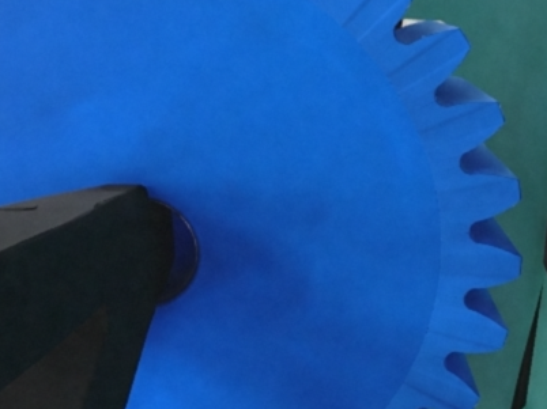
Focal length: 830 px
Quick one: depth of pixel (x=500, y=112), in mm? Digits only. 100
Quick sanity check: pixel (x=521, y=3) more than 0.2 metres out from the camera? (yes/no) Yes
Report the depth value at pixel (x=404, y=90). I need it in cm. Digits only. 10.0
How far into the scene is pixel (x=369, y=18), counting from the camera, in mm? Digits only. 98
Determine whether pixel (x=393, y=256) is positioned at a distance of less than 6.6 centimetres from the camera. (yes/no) No
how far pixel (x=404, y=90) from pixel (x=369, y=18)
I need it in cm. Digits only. 1.0
